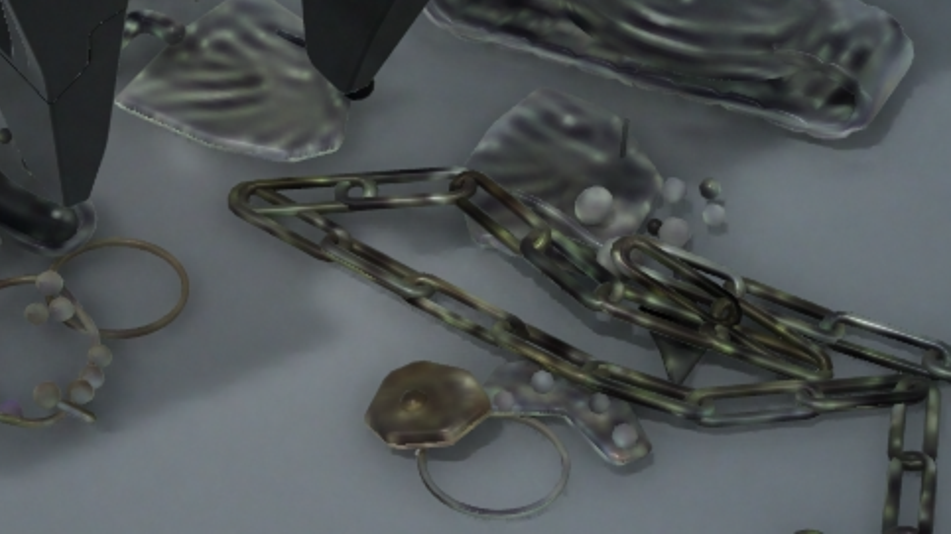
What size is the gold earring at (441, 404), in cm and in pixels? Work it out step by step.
Actual span ≈ 1.9 cm
Endpoints: (370, 404), (492, 404)
Apparent span = 492 − 370 = 122 px
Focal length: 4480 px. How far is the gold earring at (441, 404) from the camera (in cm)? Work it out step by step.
Depth = focal length × actual span / apparent span = 4480 × 1.9 / 122 = 69.8 cm
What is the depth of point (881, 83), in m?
0.72
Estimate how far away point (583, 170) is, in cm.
71.5
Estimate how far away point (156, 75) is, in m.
0.73
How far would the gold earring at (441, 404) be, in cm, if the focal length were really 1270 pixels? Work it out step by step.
Depth = focal length × actual span / apparent span = 1270 × 1.9 / 122 = 19.8 cm
